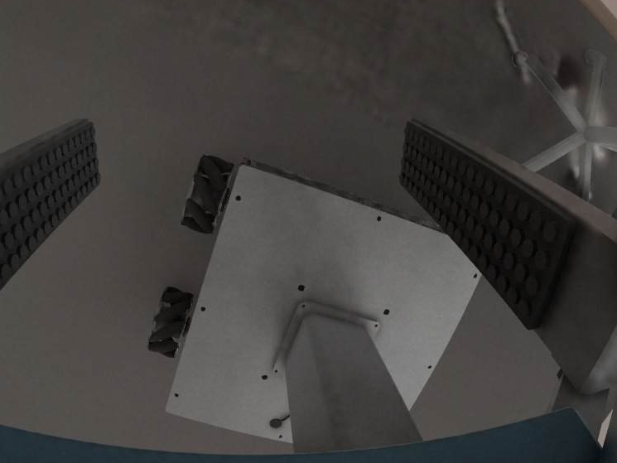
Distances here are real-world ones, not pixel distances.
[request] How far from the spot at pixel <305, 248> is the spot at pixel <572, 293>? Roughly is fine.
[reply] 0.70 m
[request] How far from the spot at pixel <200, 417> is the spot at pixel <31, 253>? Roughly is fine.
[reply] 0.88 m
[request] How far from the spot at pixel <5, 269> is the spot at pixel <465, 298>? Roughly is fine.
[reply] 0.87 m
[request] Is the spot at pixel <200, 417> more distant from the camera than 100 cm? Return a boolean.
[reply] false
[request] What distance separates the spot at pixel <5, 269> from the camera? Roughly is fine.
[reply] 0.06 m
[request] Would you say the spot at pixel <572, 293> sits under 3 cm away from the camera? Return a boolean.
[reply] false
